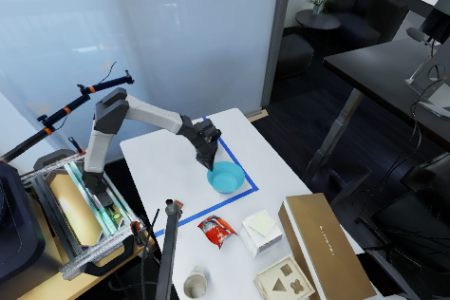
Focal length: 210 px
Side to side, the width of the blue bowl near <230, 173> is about 16.0 cm.
